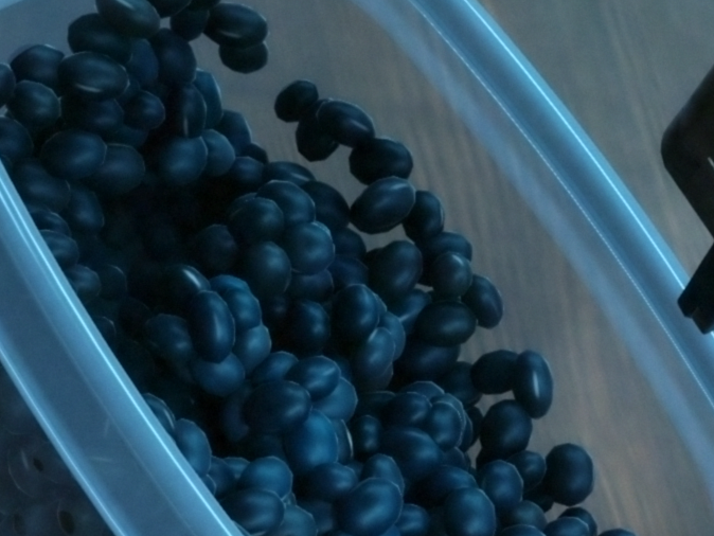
* **estimated 3D distance, pixel 126,30 to pixel 318,204:** 0.049 m
* **depth at pixel 538,371:** 0.551 m
* **farther one between pixel 180,55 and pixel 710,154:** Pixel 180,55
* **range to pixel 126,30:** 0.540 m
* **pixel 97,290 depth estimate:** 0.527 m
